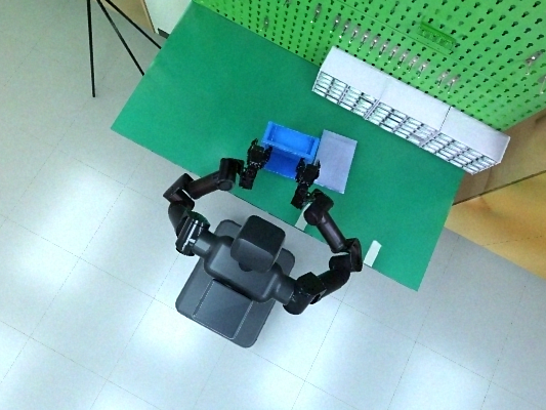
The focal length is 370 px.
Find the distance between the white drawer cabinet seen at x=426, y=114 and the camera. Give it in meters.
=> About 1.88 meters
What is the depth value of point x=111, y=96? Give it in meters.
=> About 2.86 meters
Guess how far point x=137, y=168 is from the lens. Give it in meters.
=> About 2.78 meters
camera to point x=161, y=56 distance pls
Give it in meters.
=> About 2.05 meters
